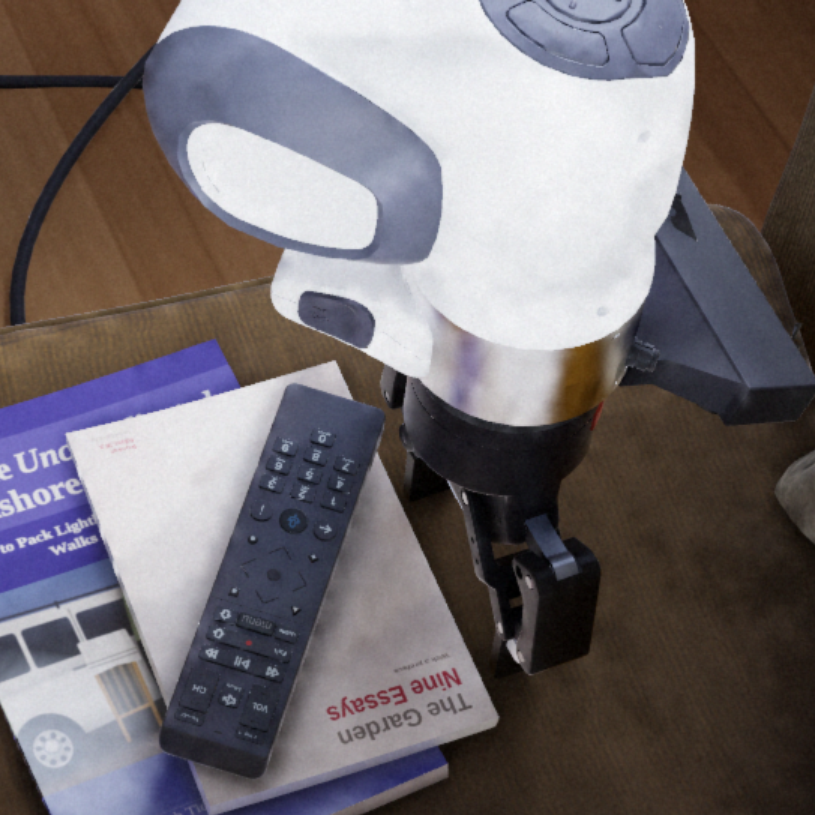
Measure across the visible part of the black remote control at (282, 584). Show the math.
Actual size ≈ 4.5 cm
Edges: (220, 562), (325, 599)
Size in the image = √((325 - 220)² + (599 - 562)²) = 111 px
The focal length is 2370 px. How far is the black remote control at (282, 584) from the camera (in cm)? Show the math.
Depth = focal length · actual size / size in the image = 2370 · 4.5 / 111 = 96.1 cm
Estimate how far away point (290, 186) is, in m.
0.77
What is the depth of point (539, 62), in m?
0.72
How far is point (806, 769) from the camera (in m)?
0.99
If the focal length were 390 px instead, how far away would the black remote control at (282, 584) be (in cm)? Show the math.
Depth = focal length · actual size / size in the image = 390 · 4.5 / 111 = 15.8 cm
